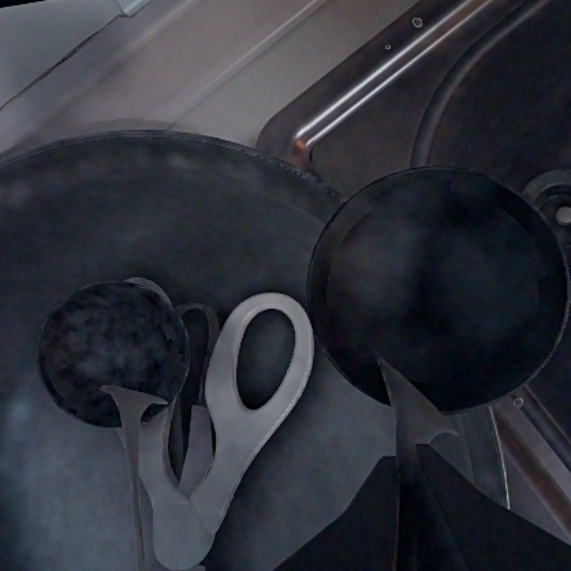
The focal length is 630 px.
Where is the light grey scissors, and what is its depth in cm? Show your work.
Location: (185, 518)
Opposite edges: (155, 554), (274, 292)
Apparent size = √((274 − 155)² + (554 − 292)²) = 288 px
Real size ≈ 12.3 cm
Distance = focal length × real size / apparent size = 630 × 12.3 / 288 = 26.9 cm
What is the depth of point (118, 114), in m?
0.310
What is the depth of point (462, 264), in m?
0.185
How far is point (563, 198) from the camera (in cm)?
48.7
